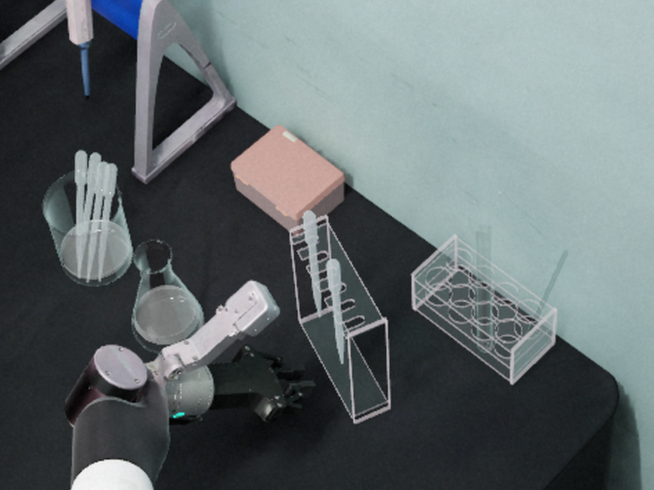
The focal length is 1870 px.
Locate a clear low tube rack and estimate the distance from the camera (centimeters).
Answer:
[431, 294], 221.7 centimeters

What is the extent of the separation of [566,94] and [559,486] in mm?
514

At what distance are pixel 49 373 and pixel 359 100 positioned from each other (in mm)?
484

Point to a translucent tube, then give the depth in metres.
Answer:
(92, 164), 2.188 metres

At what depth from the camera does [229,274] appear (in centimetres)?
225.8

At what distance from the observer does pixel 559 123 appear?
1.87m

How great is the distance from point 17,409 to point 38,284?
6.79 inches

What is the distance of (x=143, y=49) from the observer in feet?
7.19

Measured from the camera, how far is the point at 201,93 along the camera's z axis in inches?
95.23

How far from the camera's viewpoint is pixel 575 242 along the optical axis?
2.00m

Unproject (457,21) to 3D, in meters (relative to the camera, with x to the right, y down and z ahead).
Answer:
(0.131, -0.224, 1.874)

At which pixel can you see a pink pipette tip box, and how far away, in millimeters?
(287,162), 2279 millimeters

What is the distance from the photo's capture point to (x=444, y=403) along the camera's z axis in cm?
214.3

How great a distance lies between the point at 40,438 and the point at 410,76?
595 mm

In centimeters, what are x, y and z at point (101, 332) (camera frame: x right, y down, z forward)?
(-26.7, 10.5, 222.1)

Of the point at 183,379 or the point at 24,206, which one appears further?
the point at 24,206

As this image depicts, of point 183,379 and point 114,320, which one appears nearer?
point 183,379

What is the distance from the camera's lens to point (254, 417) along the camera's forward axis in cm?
214.6

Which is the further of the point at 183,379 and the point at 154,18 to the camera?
the point at 154,18

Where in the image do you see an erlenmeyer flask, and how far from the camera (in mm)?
[173, 310], 2150 mm

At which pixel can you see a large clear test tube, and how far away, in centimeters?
[481,271], 208.6 centimeters

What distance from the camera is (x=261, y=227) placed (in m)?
2.29
